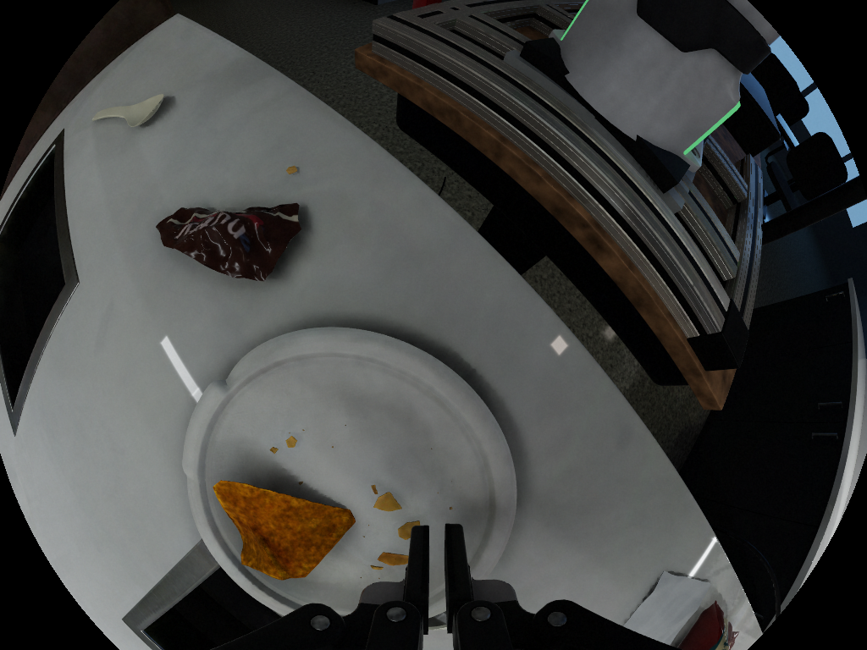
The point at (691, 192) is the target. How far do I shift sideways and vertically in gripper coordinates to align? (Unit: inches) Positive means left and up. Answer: (-9.2, 7.7)
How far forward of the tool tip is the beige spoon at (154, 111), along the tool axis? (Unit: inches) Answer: 1.7
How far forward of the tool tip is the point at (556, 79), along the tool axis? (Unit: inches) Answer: 4.2
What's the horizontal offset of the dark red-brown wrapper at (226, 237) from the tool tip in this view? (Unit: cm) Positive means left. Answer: 9.1
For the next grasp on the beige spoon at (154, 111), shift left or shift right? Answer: left
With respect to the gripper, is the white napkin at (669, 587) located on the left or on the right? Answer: right
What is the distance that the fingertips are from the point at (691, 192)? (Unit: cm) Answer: 32.4
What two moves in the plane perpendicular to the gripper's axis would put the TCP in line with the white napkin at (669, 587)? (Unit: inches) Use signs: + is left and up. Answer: (-7.0, -4.7)
